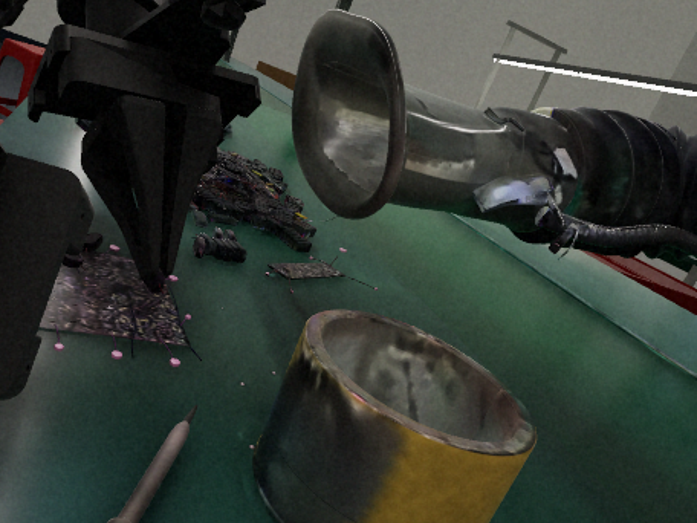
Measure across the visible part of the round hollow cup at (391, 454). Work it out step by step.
True size ≈ 8.3 cm
Edges: (276, 397), (498, 508)
Size in pixels = sqrt((498 - 276)^2 + (508 - 397)^2) = 248 px
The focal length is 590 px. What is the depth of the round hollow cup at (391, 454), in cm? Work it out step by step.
Depth = focal length * true size / size in pixels = 590 * 8.3 / 248 = 19.7 cm
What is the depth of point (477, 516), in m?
0.19
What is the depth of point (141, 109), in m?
0.26
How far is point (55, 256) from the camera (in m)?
0.16
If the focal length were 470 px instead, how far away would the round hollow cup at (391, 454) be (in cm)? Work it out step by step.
Depth = focal length * true size / size in pixels = 470 * 8.3 / 248 = 15.7 cm
